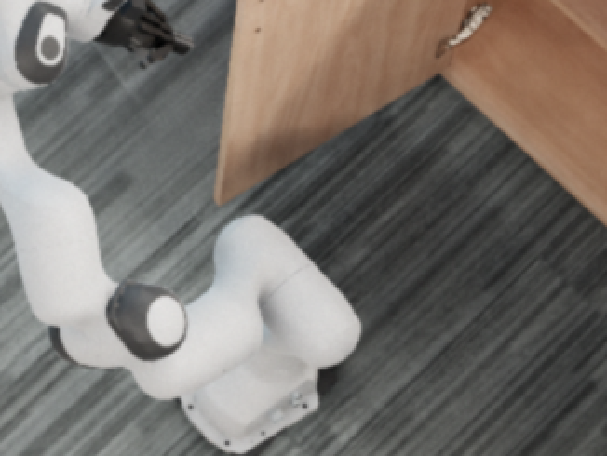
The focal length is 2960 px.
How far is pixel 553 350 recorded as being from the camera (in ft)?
15.14

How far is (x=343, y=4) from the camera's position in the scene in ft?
13.74

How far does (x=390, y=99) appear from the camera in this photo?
4687 millimetres

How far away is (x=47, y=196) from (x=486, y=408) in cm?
95.6

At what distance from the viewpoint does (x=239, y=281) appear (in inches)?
163.72

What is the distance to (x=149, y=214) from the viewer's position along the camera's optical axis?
15.262 feet

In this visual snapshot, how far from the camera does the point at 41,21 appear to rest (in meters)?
3.91

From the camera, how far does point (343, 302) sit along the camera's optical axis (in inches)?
165.89

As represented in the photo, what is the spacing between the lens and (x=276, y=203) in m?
4.67

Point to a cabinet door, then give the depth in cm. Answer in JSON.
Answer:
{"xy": [354, 0], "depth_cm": 420.2}

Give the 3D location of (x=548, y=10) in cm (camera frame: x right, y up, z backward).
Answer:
(39.6, 35.2, -478.1)

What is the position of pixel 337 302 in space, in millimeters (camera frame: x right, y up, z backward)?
(49, -106, -4204)

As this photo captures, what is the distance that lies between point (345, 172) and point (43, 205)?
0.89 m
